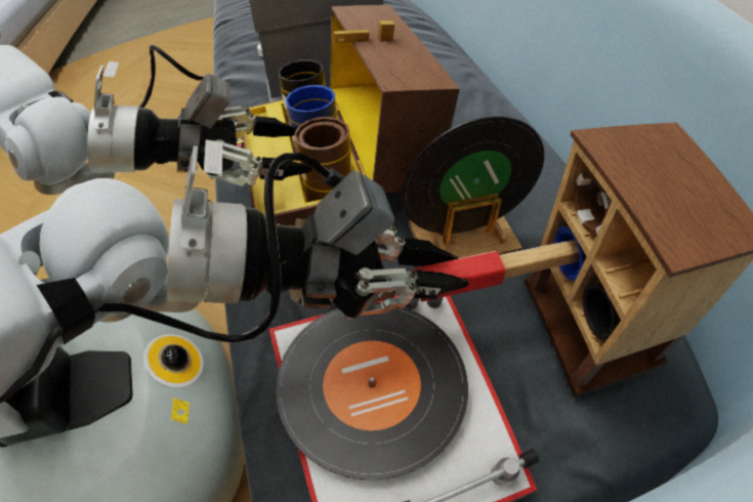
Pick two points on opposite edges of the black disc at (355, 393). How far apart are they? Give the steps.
Actual size ≈ 17.3 cm
Edge pixels: (275, 395), (468, 392)
Size in the image = √((468 - 275)² + (395 - 392)²) = 193 px
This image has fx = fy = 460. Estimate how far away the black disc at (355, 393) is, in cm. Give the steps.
Distance from the camera = focal length × actual size / size in the image = 460 × 17.3 / 193 = 41.2 cm
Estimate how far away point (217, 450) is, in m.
0.67
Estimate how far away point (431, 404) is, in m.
0.40
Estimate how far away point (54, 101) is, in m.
0.38
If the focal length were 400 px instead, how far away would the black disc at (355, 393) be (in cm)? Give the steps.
Distance from the camera = focal length × actual size / size in the image = 400 × 17.3 / 193 = 35.9 cm
